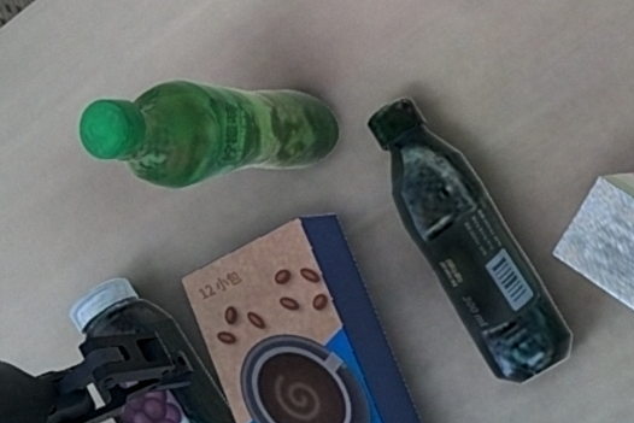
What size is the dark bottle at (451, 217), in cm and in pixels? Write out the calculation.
Actual size ≈ 16.0 cm
Opposite edges: (400, 133), (544, 372)
Size in the image = sqrt((544 - 400)^2 + (372 - 133)^2) = 279 px
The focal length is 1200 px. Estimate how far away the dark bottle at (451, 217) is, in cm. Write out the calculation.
Depth = focal length * actual size / size in the image = 1200 * 16.0 / 279 = 68.8 cm
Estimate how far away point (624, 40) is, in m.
0.698
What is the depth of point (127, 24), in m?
0.826
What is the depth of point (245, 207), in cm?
78.9
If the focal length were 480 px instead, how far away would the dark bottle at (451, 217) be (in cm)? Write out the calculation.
Depth = focal length * actual size / size in the image = 480 * 16.0 / 279 = 27.5 cm
